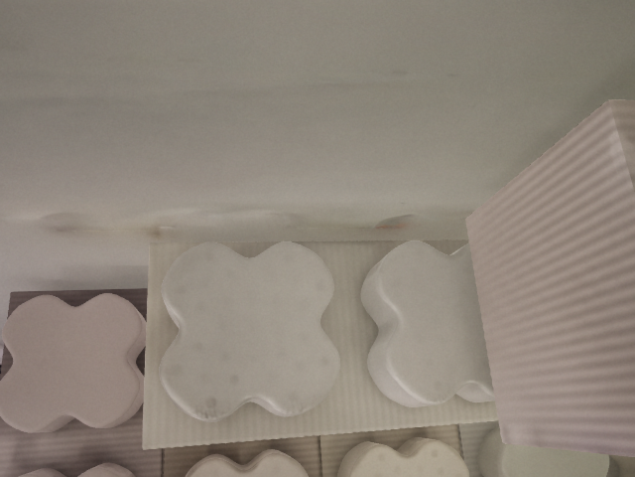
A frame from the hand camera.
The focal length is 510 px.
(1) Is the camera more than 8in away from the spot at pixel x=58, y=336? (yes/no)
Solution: Yes
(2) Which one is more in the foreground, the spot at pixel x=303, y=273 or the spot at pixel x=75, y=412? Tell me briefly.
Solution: The spot at pixel x=303, y=273, it seems.
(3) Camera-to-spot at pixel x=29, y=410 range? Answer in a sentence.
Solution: Its depth is about 17.2in.
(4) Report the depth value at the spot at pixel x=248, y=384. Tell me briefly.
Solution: Maybe 13.1in.
